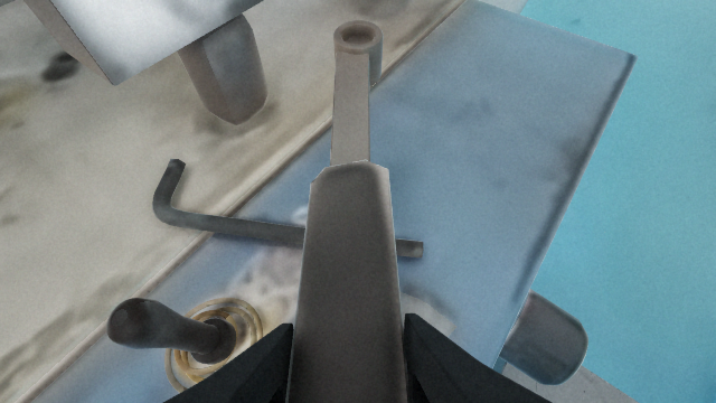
* **Euclidean the dark handled wrench at (366, 294)–the surface at (265, 396):** 34 mm.
* **Euclidean the dark grey hex key at (173, 219)–the surface at (375, 208):** 140 mm.
* **Euclidean the surface at (314, 327)–the surface at (609, 401):** 744 mm.
* **Euclidean the surface at (414, 356)–the surface at (379, 329):** 14 mm.
* **depth reading for the dark handled wrench at (366, 294):** 87 mm.
* **which nearer the surface at (414, 356) or the dark grey hex key at (173, 219):** The surface at (414, 356).
* **camera-to-surface at (379, 329) distance:** 83 mm.
* **the surface at (375, 208) observed depth:** 99 mm.
